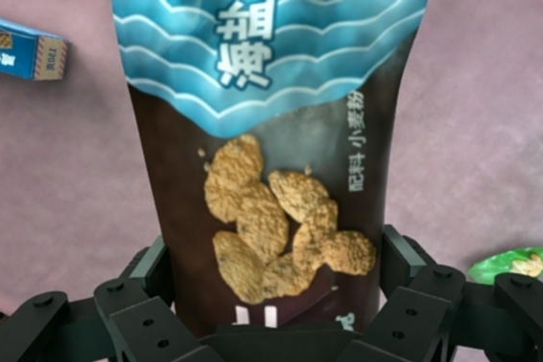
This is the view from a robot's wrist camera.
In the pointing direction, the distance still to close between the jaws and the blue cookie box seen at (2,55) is 0.228 m.
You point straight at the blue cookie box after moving 0.261 m left and 0.092 m up.
